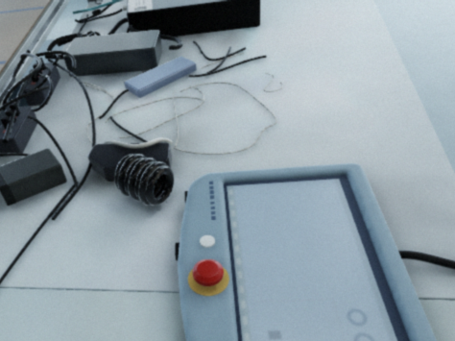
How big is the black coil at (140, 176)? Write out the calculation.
Real size ≈ 7.9 cm
Endpoints: (117, 166), (171, 191)
Size in the image = √((171 − 117)² + (191 − 166)²) = 60 px
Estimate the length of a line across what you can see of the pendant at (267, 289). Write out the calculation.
Real size ≈ 22.9 cm
Endpoints: (179, 296), (410, 280)
Size in the image = √((410 − 179)² + (296 − 280)²) = 232 px
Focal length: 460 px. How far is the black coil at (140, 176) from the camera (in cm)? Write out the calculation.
Depth = focal length × real size / size in the image = 460 × 7.9 / 60 = 60.6 cm
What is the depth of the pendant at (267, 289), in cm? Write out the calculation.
Depth = focal length × real size / size in the image = 460 × 22.9 / 232 = 45.4 cm
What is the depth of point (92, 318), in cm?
50.6
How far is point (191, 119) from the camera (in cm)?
74.5
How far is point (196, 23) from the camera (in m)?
0.94
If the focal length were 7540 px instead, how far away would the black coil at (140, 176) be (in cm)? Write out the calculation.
Depth = focal length × real size / size in the image = 7540 × 7.9 / 60 = 992.8 cm
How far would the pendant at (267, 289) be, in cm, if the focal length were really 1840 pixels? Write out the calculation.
Depth = focal length × real size / size in the image = 1840 × 22.9 / 232 = 181.6 cm
